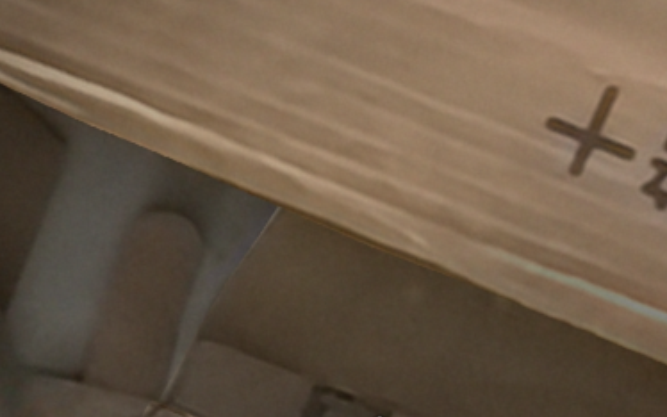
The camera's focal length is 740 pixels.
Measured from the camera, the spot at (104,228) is 29cm away.
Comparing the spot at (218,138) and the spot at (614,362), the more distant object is the spot at (614,362).
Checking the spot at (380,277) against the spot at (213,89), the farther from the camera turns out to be the spot at (380,277).
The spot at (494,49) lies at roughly 15cm from the camera.
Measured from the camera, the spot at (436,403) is 28cm away.
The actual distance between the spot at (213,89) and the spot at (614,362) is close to 18cm.
